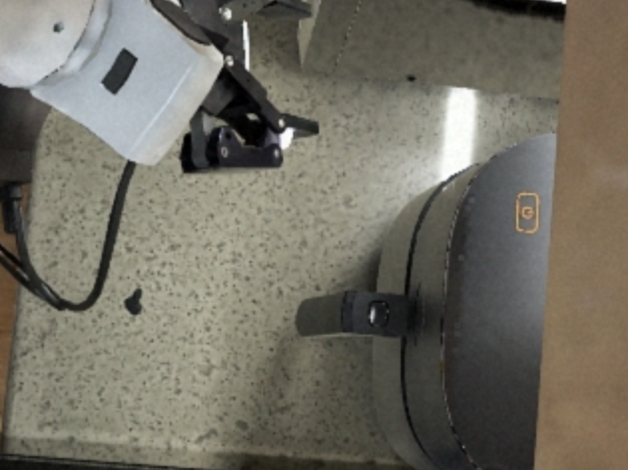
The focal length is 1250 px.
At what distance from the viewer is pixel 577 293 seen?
0.472 metres

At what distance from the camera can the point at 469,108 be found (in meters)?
1.134

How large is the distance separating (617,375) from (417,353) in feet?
1.593

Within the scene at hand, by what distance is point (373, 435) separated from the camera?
109.3 centimetres

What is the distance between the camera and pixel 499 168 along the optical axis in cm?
83.0

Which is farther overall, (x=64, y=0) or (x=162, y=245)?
(x=162, y=245)

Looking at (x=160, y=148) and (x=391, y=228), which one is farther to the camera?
(x=391, y=228)

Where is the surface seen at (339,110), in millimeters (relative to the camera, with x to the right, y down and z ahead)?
(23, -112, 1125)

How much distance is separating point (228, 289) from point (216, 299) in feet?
0.045

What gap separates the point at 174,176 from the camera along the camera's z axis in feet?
3.631

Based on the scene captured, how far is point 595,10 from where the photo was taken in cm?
48.8

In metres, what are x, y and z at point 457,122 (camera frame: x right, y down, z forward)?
(0.130, -0.102, 1.132)

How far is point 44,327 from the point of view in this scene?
42.61 inches

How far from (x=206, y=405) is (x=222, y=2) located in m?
0.489

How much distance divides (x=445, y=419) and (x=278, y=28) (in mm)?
450

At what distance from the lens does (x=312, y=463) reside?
1086mm

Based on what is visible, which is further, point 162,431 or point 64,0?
point 162,431
